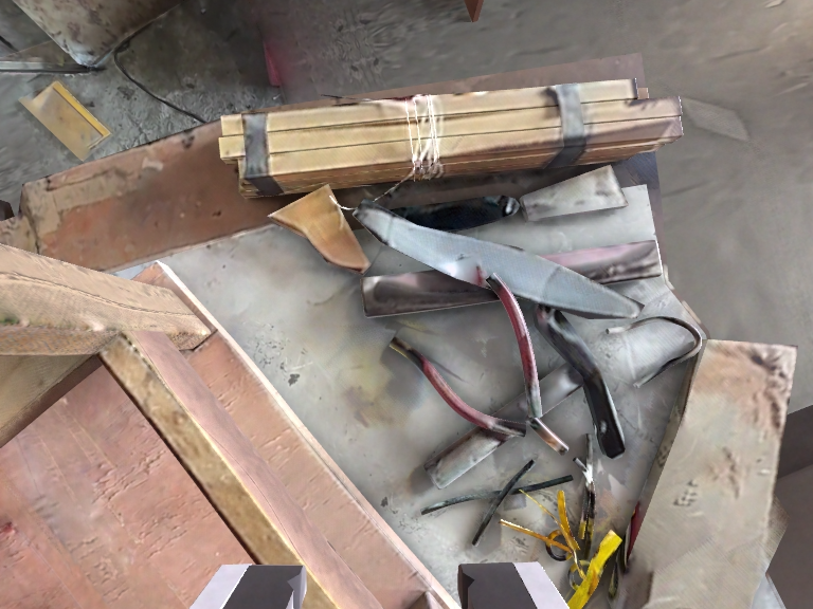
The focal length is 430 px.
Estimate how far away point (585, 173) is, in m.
0.35
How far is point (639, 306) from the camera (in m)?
0.33
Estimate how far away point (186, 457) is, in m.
0.21
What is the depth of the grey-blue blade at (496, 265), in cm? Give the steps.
Physical size ≈ 22.6 cm
Edges: (359, 221), (640, 312)
Size in the image = √((640 - 359)² + (312 - 221)²) = 295 px
Distance from the camera = focal length × physical size / size in the image = 430 × 22.6 / 295 = 32.9 cm
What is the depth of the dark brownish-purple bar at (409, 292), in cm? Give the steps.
Physical size ≈ 8.7 cm
Edges: (362, 298), (475, 285)
Size in the image = √((475 - 362)² + (298 - 285)²) = 114 px
Distance from the camera = focal length × physical size / size in the image = 430 × 8.7 / 114 = 32.8 cm
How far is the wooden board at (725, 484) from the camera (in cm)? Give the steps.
Physical size ≈ 10.2 cm
Edges: (654, 458), (783, 506)
Size in the image = √((783 - 654)² + (506 - 458)²) = 138 px
Distance from the camera = focal length × physical size / size in the image = 430 × 10.2 / 138 = 31.8 cm
